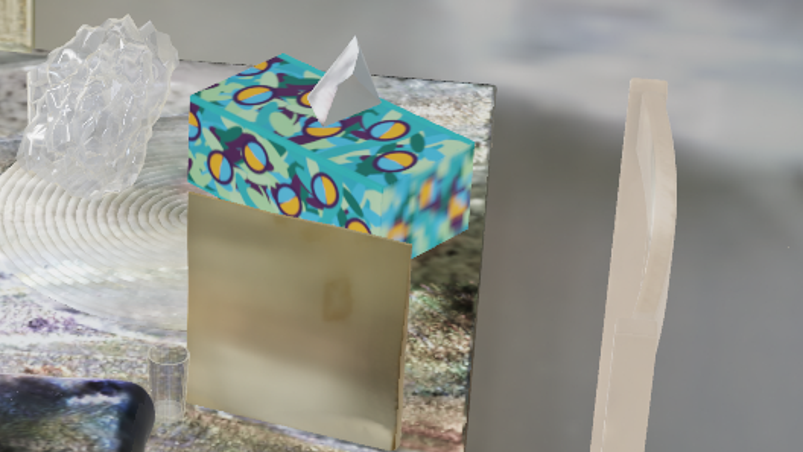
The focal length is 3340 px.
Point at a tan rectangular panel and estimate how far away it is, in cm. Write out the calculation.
Pixel: (314, 294)
Endpoints: (187, 297), (405, 348)
Apparent size = √((405 - 187)² + (348 - 297)²) = 224 px
True size ≈ 17.1 cm
Distance = focal length × true size / apparent size = 3340 × 17.1 / 224 = 255.0 cm
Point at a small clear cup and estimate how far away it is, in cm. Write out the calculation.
Pixel: (168, 356)
Endpoints: (168, 342), (168, 422)
Apparent size = 422 - 342 = 80 px
True size ≈ 6.0 cm
Distance = focal length × true size / apparent size = 3340 × 6.0 / 80 = 250.5 cm
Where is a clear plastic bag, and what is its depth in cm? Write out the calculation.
Pixel: (85, 116)
Endpoints: (60, 187), (123, 16)
Apparent size = √((123 - 60)² + (187 - 16)²) = 182 px
True size ≈ 15.8 cm
Distance = focal length × true size / apparent size = 3340 × 15.8 / 182 = 290.0 cm
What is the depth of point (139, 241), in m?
2.737
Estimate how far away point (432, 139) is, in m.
2.733
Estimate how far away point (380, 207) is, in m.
2.669
